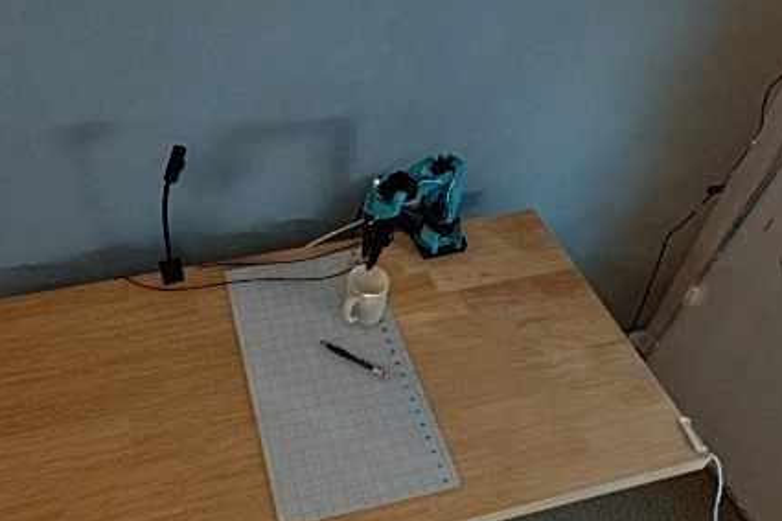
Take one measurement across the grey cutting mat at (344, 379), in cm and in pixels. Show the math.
Physical size ≈ 30.3 cm
Edges: (252, 400), (411, 365)
Apparent size = √((411 − 252)² + (400 − 365)²) = 163 px
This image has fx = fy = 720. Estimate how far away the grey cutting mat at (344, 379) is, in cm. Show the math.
Depth = focal length × physical size / apparent size = 720 × 30.3 / 163 = 133.8 cm
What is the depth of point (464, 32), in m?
1.433
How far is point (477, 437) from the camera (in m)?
1.231
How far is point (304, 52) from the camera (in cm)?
137.1
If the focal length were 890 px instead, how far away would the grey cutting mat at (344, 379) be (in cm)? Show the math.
Depth = focal length × physical size / apparent size = 890 × 30.3 / 163 = 165.4 cm
